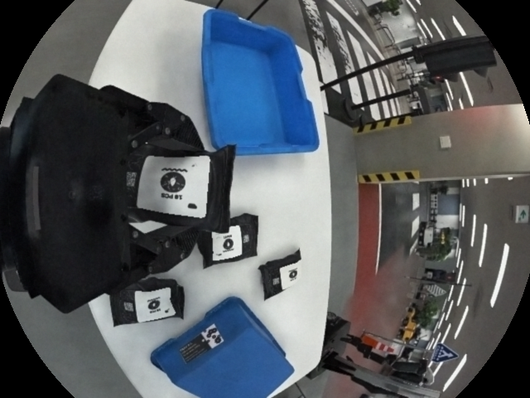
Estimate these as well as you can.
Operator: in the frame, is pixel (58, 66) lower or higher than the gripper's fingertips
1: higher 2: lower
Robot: 1
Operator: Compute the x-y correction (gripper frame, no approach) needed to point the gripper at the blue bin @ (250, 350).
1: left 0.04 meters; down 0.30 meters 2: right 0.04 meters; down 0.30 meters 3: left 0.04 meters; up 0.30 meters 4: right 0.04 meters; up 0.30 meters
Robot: 2
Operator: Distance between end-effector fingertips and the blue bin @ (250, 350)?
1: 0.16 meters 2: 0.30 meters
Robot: 2
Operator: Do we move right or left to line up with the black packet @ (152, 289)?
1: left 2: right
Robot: 1
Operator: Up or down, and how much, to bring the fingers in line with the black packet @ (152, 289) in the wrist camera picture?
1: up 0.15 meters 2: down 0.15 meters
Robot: 2
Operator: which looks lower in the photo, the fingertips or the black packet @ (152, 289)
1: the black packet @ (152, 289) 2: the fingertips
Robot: 1
